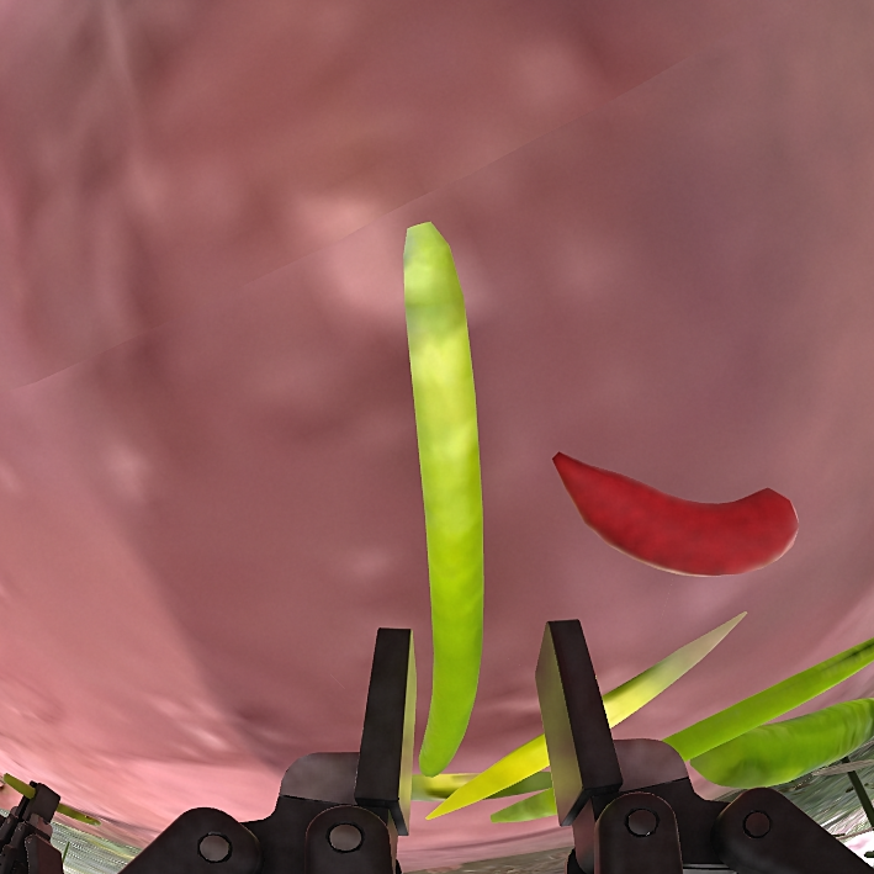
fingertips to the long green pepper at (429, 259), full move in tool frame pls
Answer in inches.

0.4 in to the left; 3.1 in up; 0.3 in forward

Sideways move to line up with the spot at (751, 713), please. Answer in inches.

4.1 in to the right

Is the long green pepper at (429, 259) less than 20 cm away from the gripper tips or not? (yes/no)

yes

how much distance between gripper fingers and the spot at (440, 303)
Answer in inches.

2.8 in

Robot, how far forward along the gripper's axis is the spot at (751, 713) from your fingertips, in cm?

0.6 cm

